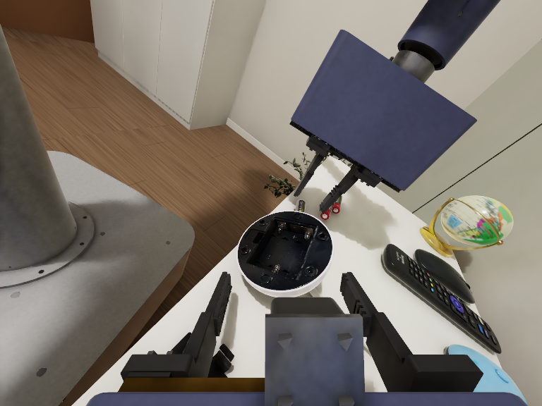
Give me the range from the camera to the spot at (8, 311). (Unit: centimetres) 38.4 centimetres
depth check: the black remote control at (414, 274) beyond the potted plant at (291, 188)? no
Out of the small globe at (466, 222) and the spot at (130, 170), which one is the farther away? the spot at (130, 170)
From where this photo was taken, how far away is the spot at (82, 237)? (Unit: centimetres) 51.4 centimetres
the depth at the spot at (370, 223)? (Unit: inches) 14.6 inches
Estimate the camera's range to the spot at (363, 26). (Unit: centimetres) 124.8 centimetres
